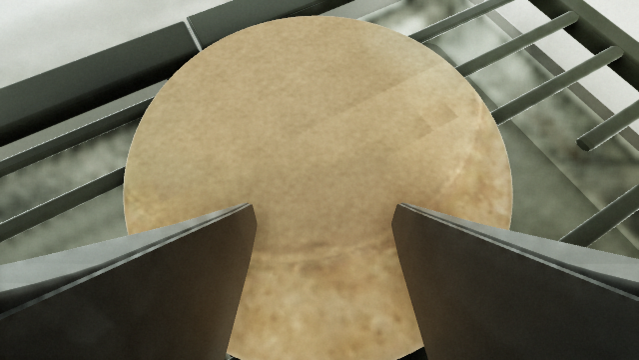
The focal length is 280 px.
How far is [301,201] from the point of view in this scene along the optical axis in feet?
0.41

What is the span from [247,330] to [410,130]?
0.372 ft

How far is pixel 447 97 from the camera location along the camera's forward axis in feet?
0.48

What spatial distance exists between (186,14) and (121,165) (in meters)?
0.13

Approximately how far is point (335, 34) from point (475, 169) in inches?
4.18

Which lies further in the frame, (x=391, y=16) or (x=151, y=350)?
(x=391, y=16)

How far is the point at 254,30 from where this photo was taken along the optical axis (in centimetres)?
16.2

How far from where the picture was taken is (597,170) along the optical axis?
0.20 meters

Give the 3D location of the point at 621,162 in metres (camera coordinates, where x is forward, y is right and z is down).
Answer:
(0.194, 0.210, -0.012)

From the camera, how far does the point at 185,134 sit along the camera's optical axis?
0.445ft

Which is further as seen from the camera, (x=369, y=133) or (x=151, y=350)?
(x=369, y=133)

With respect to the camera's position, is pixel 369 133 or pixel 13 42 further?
pixel 13 42

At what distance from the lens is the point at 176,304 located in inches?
1.84

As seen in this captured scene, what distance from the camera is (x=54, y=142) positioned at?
146 millimetres

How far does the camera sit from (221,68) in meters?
0.15

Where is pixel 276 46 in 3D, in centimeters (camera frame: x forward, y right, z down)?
(15.7, -2.4, -7.5)

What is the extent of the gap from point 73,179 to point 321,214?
18.9 centimetres
